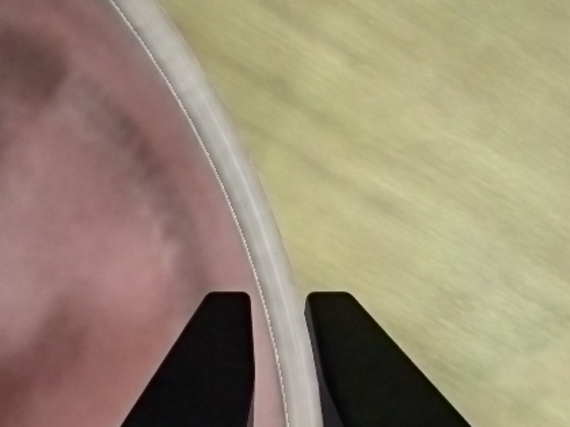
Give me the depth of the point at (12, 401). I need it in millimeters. I'd say 142 mm.
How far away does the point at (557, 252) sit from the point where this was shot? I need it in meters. It's about 0.207 m away.
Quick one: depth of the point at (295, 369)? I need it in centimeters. It's 6.2 cm away.
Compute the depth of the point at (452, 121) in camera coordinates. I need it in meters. Somewhere near 0.204 m.
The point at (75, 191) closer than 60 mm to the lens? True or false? false
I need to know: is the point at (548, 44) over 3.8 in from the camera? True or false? true
